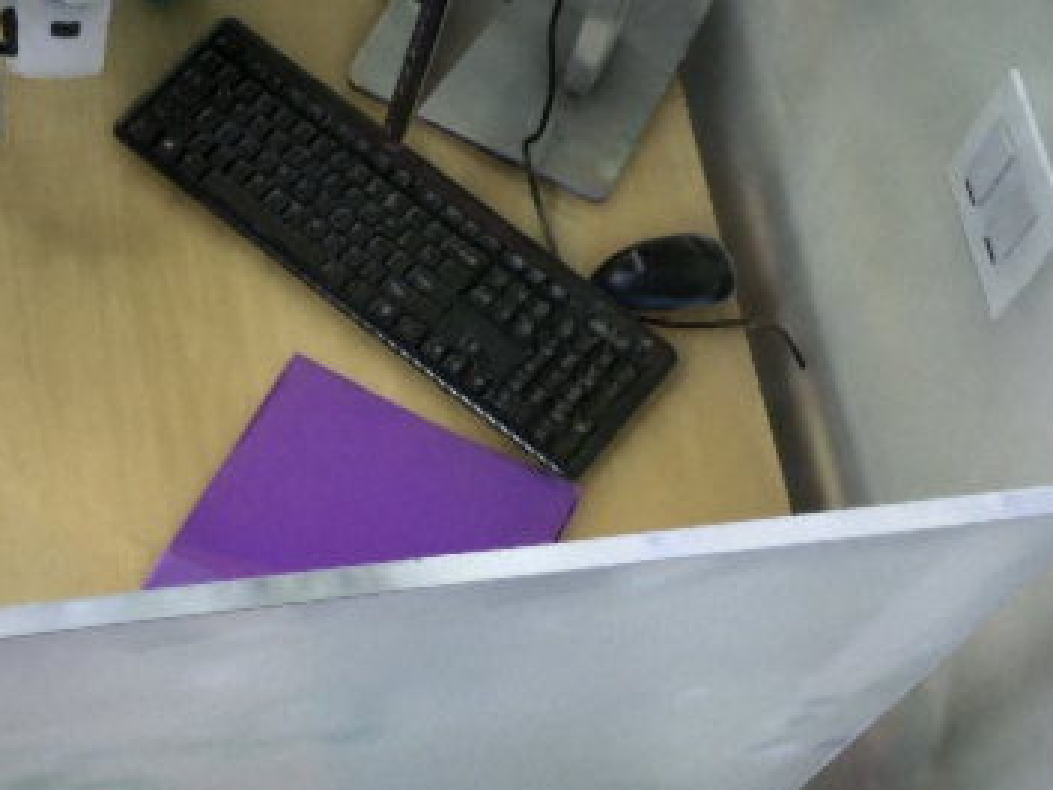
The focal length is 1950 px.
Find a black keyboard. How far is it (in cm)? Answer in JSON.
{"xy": [550, 323], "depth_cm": 145.5}
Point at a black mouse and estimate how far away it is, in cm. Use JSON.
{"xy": [702, 266], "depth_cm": 147.8}
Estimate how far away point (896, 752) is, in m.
1.48
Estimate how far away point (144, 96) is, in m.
1.50
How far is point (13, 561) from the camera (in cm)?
136.0
